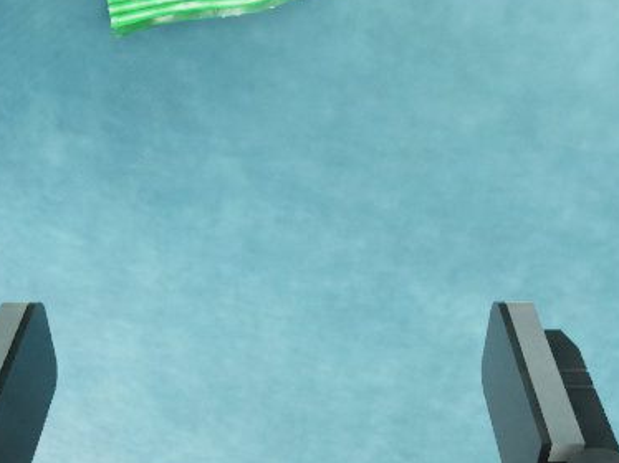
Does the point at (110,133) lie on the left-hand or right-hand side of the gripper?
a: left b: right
a
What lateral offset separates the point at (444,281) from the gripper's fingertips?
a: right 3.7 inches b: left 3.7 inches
a
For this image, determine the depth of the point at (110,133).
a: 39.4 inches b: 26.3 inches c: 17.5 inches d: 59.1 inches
c
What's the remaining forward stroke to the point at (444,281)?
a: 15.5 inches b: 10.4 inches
b
